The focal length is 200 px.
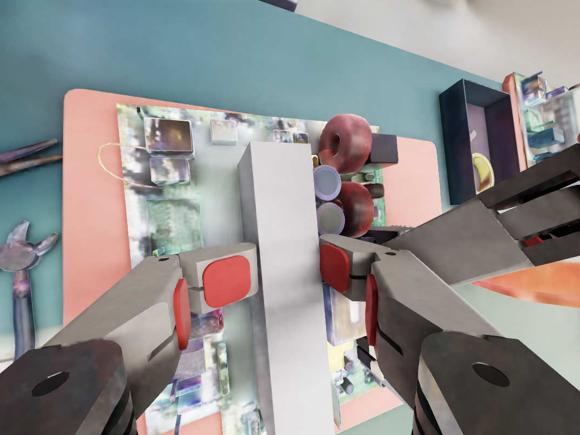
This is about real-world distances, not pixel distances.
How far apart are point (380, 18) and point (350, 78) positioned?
5.342ft

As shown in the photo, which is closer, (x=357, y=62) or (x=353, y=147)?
(x=353, y=147)

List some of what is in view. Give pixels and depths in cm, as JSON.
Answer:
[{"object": "side cutters", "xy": [25, 339], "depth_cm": 14.8}]

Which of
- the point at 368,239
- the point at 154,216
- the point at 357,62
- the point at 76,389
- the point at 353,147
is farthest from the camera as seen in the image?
the point at 357,62

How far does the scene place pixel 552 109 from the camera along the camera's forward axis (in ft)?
1.623

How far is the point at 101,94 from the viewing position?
17.4 centimetres

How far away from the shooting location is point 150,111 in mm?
177

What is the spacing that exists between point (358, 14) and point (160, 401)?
6.305 feet

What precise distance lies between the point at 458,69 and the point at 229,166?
0.510m

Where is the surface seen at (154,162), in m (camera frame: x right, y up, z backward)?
(-0.112, 0.045, -0.159)

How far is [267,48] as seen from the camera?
26.1 centimetres

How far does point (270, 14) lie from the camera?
0.267 meters

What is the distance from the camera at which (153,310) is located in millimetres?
73

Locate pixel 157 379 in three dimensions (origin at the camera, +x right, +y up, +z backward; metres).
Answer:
(-0.052, -0.063, -0.076)

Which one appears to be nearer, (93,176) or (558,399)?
(558,399)

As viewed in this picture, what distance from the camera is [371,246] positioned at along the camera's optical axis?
0.141 meters

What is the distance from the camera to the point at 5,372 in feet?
0.151

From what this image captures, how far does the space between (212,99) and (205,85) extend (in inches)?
0.68
